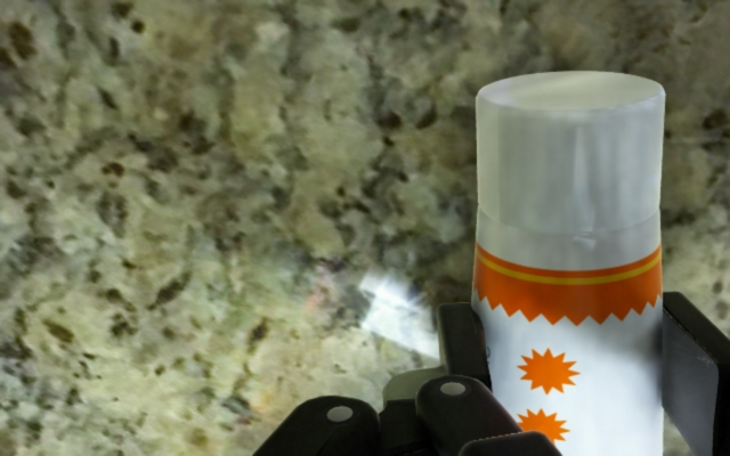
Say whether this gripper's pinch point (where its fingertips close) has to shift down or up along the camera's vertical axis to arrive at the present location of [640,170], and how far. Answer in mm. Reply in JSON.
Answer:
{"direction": "up", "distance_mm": 33}

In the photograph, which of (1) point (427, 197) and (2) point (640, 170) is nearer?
(2) point (640, 170)

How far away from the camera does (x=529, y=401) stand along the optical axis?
0.155 metres

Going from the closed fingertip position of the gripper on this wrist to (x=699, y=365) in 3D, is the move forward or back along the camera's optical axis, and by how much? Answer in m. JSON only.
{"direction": "back", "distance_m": 0.032}

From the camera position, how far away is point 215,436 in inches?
7.69

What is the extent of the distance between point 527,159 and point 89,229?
10.4cm

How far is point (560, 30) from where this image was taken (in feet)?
0.543

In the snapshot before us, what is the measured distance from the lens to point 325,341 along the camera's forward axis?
0.187 metres

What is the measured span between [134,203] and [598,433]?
113 mm

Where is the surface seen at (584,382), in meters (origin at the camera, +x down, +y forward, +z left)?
(0.030, 0.150, -0.042)

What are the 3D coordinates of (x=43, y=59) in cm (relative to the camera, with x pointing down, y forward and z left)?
(-3.7, 17.0, 7.0)

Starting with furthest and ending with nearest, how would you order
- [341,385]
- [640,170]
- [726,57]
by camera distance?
[341,385] → [726,57] → [640,170]

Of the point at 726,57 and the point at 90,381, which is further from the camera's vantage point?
the point at 90,381

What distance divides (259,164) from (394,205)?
0.105ft

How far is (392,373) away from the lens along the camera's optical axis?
0.189 metres

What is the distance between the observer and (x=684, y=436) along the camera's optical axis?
0.149 meters

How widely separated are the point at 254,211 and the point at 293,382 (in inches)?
1.74

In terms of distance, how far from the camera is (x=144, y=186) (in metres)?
0.177

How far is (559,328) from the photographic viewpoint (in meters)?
0.146

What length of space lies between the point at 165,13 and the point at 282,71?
28mm

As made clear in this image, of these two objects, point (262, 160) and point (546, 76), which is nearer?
point (546, 76)

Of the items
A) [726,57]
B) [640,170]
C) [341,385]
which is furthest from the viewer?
[341,385]

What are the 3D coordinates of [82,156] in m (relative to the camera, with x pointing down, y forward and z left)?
(-0.016, 0.176, 0.064)

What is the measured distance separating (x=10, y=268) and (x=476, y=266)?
110 mm

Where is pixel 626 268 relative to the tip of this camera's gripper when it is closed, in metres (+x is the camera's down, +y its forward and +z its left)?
(-0.016, -0.031, -0.005)

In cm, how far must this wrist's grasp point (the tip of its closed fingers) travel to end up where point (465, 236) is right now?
2.9

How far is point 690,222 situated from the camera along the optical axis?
177 millimetres
